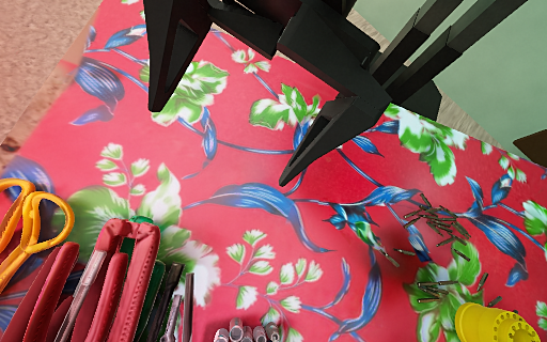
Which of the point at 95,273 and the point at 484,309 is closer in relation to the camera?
the point at 95,273

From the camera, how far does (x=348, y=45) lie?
0.405ft

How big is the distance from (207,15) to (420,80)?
28.74 inches

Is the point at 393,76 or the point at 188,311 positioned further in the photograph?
the point at 393,76

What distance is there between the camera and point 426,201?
0.974 feet

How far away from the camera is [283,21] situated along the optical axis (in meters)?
0.16

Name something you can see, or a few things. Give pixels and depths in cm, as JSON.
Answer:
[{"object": "metal cylinder", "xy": [274, 333], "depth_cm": 20.9}, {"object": "yellow handled scissors", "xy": [22, 250], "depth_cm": 20.1}, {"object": "metal rod", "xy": [174, 307], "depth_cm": 21.6}, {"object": "red handled cutters", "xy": [42, 307], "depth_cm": 16.9}]

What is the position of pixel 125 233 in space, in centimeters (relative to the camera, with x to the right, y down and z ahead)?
(-12.3, 5.2, 19.4)

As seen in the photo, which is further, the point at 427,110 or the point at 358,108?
the point at 427,110

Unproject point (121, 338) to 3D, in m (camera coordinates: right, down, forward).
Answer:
(-0.116, 0.127, 0.178)

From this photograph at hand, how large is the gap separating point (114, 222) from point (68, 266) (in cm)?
4.2

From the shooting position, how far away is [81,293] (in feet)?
0.57

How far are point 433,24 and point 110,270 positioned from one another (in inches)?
29.89

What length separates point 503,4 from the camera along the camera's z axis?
1.555 feet

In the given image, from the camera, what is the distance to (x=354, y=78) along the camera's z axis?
5.04 inches

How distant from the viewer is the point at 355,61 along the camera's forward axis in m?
0.13

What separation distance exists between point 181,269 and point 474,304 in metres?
0.33

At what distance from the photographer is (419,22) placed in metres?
0.56
